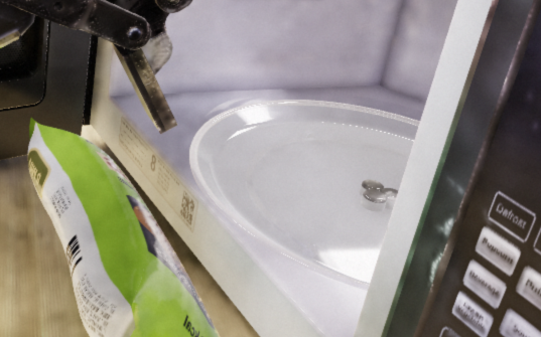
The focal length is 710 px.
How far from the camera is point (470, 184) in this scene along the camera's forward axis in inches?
7.59

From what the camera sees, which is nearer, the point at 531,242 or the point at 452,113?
the point at 531,242

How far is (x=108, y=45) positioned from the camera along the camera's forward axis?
0.486 metres

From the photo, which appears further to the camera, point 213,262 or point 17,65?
point 17,65

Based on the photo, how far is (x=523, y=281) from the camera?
0.603ft

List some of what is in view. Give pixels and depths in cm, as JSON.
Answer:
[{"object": "green white food packet", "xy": [136, 259], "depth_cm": 23.9}]

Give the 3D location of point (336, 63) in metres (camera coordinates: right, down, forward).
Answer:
(0.057, -0.090, 0.601)

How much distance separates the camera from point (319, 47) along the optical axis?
589mm

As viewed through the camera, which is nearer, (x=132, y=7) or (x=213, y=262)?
(x=132, y=7)

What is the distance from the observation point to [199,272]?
1.359 ft

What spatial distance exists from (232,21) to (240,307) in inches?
9.67

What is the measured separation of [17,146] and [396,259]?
11.99 inches

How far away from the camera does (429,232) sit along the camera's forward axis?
8.14 inches

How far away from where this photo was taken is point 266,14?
0.544 meters

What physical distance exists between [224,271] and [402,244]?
0.455 ft

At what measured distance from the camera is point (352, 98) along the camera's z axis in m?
0.594

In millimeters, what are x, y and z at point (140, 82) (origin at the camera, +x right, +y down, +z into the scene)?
(-48, -31, 257)

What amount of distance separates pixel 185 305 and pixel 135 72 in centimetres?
8.7
